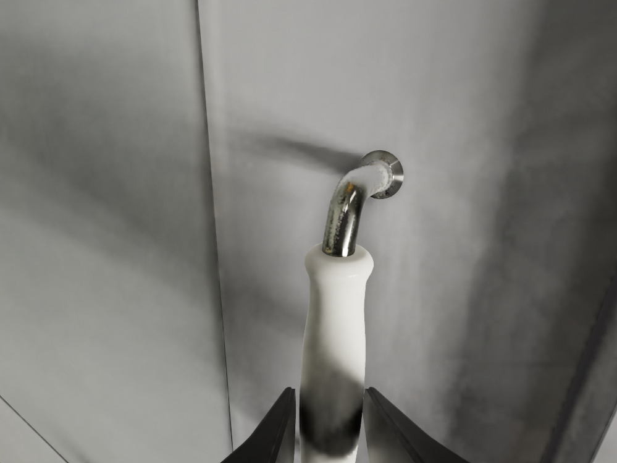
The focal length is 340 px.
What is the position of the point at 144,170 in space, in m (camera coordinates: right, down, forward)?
(-0.076, -0.028, 0.157)

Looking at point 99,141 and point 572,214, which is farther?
point 99,141

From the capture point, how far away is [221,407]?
18.3 centimetres

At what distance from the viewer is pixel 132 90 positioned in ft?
0.475

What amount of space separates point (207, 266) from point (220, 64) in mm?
83

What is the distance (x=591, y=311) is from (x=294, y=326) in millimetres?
92

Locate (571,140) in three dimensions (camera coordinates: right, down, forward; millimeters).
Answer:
(57, -20, 73)

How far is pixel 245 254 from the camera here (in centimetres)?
13.6

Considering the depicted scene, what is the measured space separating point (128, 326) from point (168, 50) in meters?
0.162

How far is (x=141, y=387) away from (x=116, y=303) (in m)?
0.062

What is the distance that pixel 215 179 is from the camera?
13.2 cm

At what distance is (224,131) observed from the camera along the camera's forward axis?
0.402 feet

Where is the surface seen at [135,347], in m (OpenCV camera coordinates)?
(-0.109, 0.073, 0.215)

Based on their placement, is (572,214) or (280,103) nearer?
(572,214)

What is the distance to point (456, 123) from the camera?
8.3 centimetres

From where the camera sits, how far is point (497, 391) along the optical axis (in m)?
0.098

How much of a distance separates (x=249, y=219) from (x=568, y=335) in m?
0.103

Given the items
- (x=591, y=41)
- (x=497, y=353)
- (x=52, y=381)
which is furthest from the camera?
(x=52, y=381)

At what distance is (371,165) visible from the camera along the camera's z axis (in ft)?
0.293

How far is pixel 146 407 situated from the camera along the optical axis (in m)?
0.233

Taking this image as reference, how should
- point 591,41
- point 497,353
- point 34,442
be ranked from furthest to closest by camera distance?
1. point 34,442
2. point 497,353
3. point 591,41

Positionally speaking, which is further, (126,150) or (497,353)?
(126,150)

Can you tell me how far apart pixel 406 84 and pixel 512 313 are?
0.066 m
